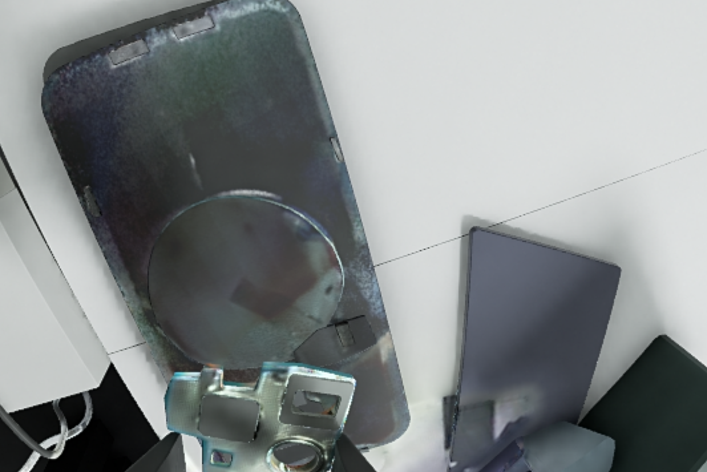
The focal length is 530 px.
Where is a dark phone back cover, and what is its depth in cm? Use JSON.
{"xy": [205, 99], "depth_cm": 13.6}
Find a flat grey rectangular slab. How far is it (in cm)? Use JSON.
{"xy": [537, 347], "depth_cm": 17.4}
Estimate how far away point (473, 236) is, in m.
0.157
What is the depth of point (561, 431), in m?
0.183
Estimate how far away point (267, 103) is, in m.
0.137
